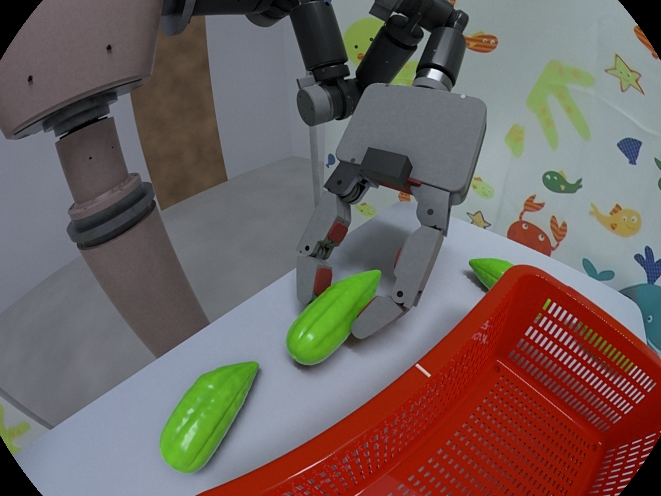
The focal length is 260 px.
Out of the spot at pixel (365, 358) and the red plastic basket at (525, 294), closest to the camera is the red plastic basket at (525, 294).
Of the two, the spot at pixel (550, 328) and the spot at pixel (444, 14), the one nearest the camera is the spot at pixel (550, 328).
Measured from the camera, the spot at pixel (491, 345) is 20.7 centimetres away.
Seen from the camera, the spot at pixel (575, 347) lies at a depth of 15.8 centimetres.
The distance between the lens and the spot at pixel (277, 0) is 32.6 centimetres.
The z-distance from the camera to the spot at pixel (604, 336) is 13.2 centimetres.
